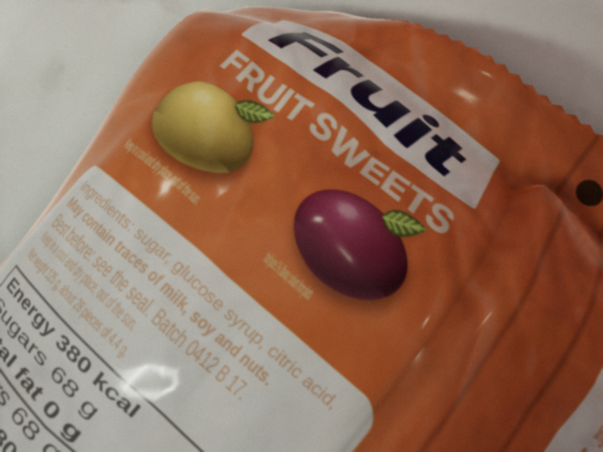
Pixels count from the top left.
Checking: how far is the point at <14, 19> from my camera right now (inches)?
5.2 in
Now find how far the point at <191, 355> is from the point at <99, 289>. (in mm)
13 mm
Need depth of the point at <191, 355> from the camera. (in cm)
6.9 cm
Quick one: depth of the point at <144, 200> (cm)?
7.5 cm
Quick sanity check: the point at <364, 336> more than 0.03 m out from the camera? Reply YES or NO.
YES
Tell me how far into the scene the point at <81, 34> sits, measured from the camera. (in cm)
13.2 cm
